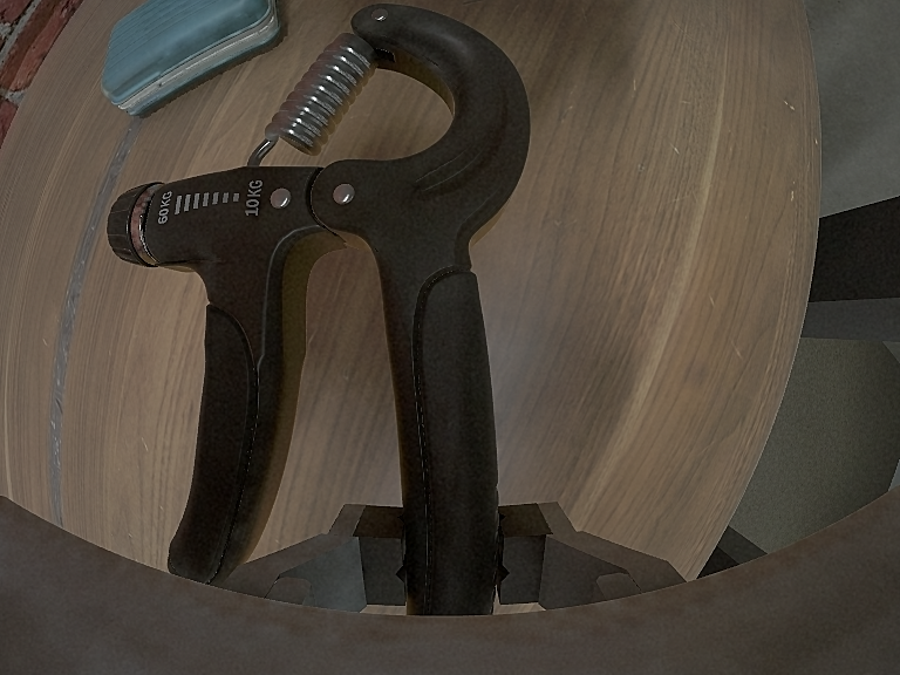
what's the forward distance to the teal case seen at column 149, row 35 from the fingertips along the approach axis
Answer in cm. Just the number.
5.0

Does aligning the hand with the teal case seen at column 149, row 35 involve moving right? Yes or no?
No

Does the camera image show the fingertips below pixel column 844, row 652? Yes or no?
No

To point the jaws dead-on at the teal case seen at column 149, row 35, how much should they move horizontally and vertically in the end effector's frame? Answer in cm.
17.3 left; 21.9 up

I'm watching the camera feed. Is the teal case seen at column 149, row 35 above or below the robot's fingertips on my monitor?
Above

